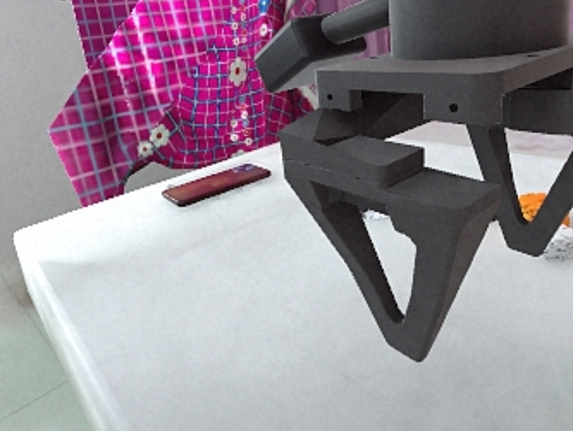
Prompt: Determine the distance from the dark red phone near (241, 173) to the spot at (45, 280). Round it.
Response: 33cm

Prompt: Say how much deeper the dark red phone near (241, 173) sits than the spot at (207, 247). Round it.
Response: 20cm

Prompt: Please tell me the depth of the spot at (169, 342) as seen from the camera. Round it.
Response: 37cm

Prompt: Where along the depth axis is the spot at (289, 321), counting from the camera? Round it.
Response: 38cm

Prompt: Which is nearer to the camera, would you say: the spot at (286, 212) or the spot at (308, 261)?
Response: The spot at (308, 261)

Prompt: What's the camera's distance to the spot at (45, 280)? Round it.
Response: 49cm

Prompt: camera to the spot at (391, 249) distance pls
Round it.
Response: 47cm

